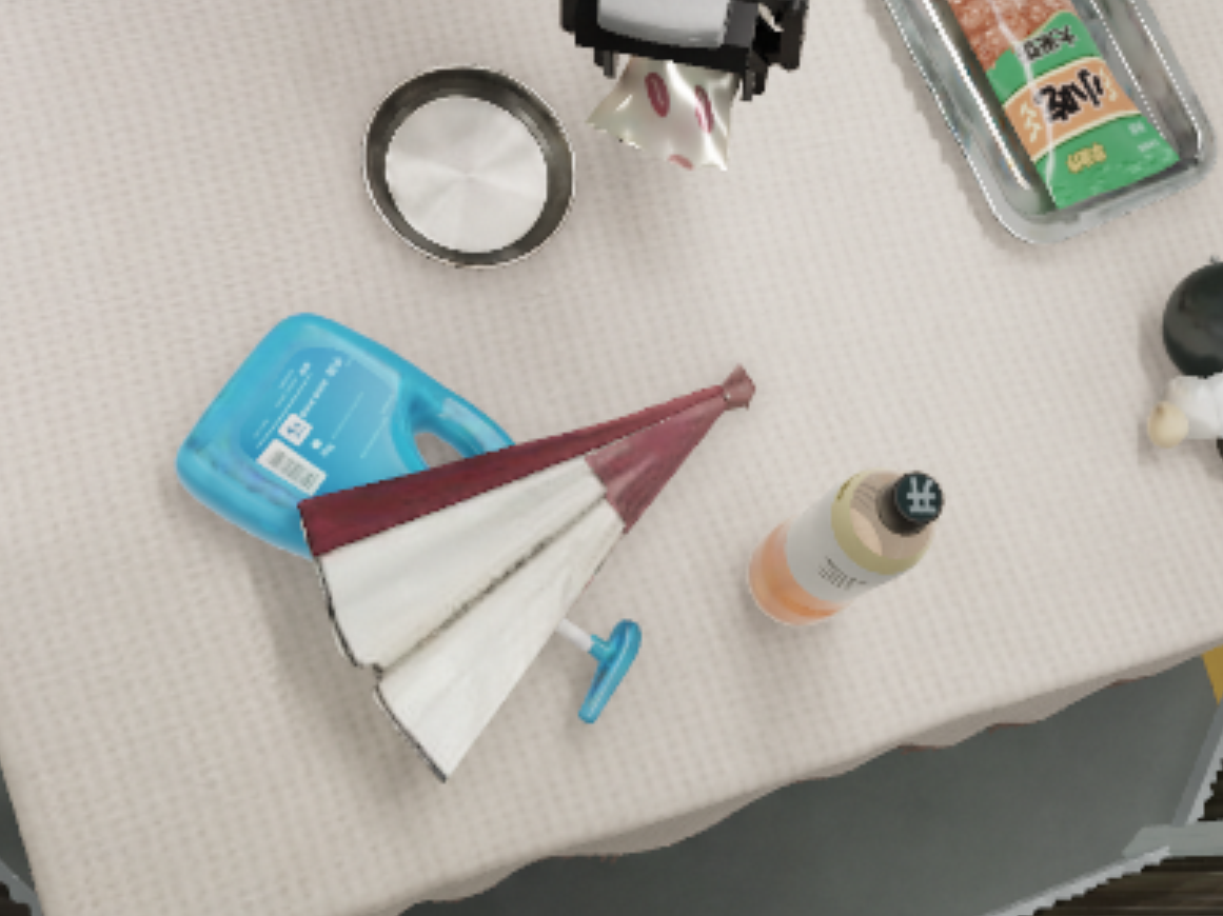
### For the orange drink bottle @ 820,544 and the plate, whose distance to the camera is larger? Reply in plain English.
Comparing the orange drink bottle @ 820,544 with the plate, the object at greater depth is the plate.

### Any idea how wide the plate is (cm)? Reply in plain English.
Edge to edge, the plate spans 14.0 cm.

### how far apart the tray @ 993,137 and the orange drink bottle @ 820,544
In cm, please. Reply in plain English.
Measured in 3D, the distance from the tray @ 993,137 to the orange drink bottle @ 820,544 is 41.1 cm.

